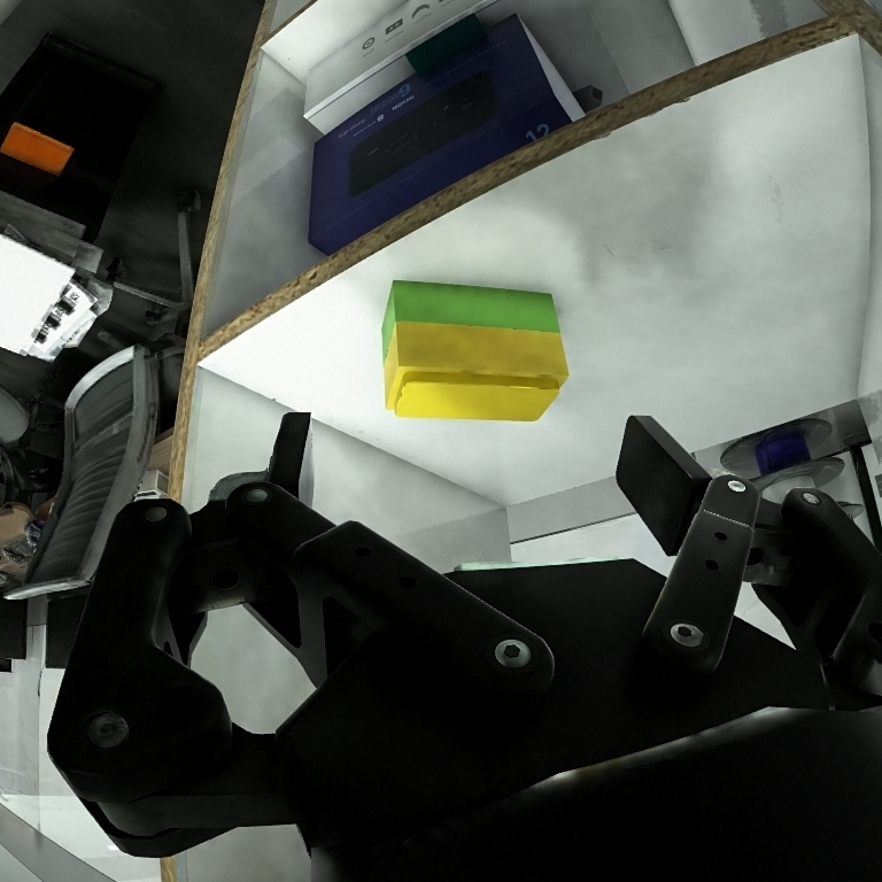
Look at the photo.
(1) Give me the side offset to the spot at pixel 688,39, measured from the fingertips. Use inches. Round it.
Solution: My estimate is 9 in right.
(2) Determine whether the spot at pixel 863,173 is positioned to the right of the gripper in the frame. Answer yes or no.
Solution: Yes
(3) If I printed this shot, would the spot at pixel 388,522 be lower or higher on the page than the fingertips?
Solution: The spot at pixel 388,522 is lower in the shot.
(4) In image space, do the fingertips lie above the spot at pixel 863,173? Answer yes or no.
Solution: No.
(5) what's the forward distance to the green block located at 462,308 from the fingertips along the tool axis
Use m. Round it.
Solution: The green block located at 462,308: 0.06 m.
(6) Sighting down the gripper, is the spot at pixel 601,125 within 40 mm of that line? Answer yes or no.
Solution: No
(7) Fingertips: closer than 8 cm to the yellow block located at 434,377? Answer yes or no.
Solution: Yes
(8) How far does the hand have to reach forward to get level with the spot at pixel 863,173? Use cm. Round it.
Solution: It's 2 cm.
